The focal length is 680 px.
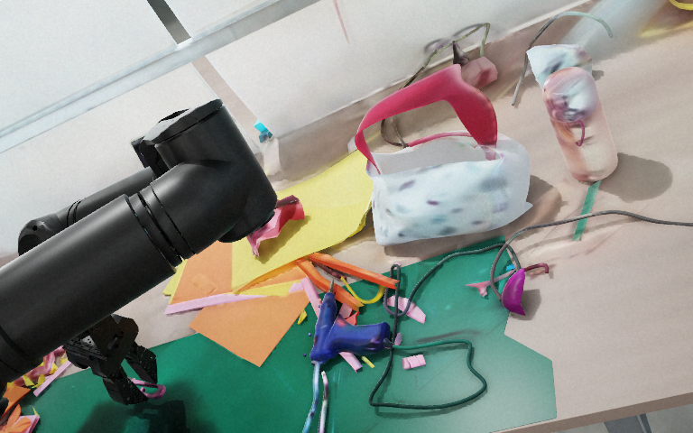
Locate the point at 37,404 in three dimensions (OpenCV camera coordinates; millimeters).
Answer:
(-554, 337, 1223)

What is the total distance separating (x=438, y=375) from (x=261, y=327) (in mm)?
329

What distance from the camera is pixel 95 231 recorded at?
1.878 ft

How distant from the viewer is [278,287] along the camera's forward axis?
3.669 feet

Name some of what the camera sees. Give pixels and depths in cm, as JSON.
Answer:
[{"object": "pink bottle", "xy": [596, 133], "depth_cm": 89.8}, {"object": "blue hot glue gun", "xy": [323, 350], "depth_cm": 95.5}, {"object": "pink handled thread snips", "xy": [160, 391], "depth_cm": 102.6}, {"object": "black glue gun cable", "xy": [370, 402], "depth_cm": 86.8}, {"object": "long pink paper strip", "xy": [227, 298], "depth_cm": 116.2}]

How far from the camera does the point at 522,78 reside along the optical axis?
1160 mm

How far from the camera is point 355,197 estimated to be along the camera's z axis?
1.167m

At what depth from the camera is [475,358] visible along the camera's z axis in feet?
2.815

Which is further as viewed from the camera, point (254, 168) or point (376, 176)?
point (376, 176)

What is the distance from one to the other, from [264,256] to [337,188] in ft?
0.569

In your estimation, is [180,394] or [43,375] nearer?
[180,394]

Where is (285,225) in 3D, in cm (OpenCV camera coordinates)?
(-10.8, 1.7, 120.7)

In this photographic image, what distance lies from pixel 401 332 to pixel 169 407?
39.6 cm

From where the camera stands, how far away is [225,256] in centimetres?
124.1

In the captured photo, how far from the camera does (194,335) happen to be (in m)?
1.144

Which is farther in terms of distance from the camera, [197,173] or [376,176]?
[376,176]

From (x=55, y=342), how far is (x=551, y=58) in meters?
0.841

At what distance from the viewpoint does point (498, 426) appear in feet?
2.575
